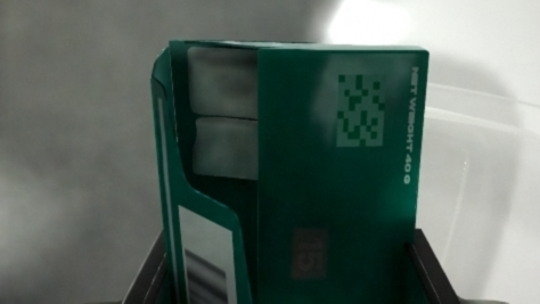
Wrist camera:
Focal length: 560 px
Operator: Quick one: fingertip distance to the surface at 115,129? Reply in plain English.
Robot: Straight-line range from the fingertips to the surface at 115,129: 12.2 cm.
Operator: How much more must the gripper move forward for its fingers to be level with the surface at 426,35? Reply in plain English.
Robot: In the gripper's forward direction, the gap from the tips to the surface at 426,35 measures 10.0 cm.
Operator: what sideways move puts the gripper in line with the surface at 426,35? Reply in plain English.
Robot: Relative to the jaws, the side-to-side position of the surface at 426,35 is 5.3 cm to the right.
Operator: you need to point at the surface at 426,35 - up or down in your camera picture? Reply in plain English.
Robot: In image space, the end effector points at the surface at 426,35 after moving up.
